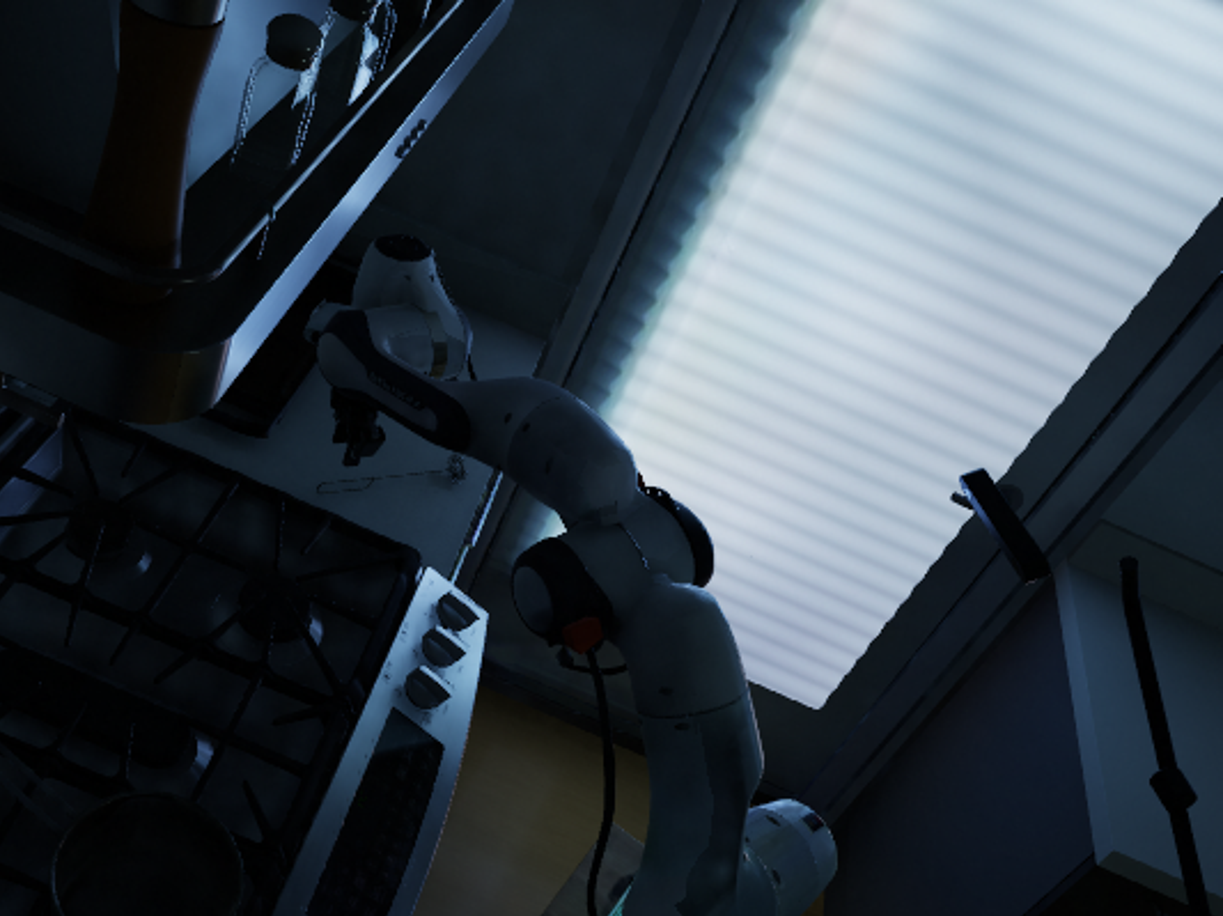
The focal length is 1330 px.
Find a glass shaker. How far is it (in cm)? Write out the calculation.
Pixel: (276, 102)
Opposite edges: (241, 111), (307, 131)
Size in pixels = √((307 − 241)² + (131 − 111)²) = 69 px
Real size ≈ 4.0 cm
Distance from the camera = focal length × real size / size in pixels = 1330 × 4.0 / 69 = 77.1 cm
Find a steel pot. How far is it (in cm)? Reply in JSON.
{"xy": [159, 836], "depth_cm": 127.4}
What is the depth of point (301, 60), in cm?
76.7
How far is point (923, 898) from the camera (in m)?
2.316
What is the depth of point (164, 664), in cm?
156.9
